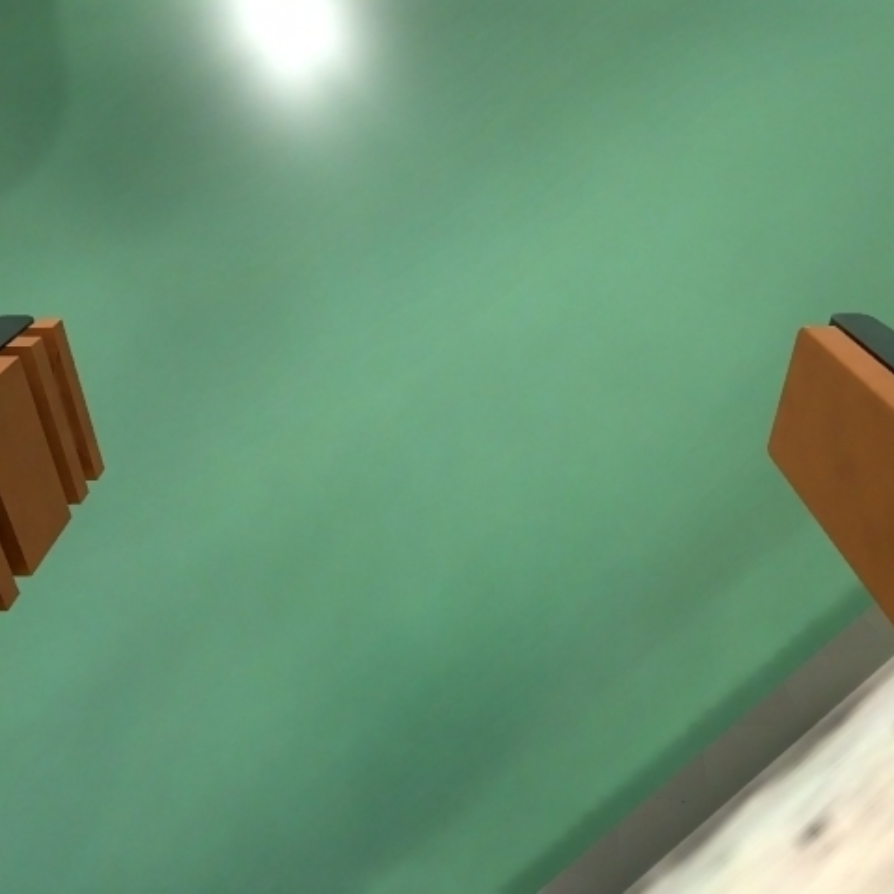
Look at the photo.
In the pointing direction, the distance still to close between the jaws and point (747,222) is 125 millimetres.
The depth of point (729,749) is 162 millimetres.
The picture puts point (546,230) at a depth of 188 millimetres.
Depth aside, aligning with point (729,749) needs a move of 62 millimetres right and 108 millimetres down.
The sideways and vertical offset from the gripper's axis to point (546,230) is 28 millimetres right and 18 millimetres down.
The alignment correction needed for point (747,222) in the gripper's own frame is 80 millimetres right and 17 millimetres down.
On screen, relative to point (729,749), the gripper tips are higher.
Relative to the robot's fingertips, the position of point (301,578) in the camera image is lower.
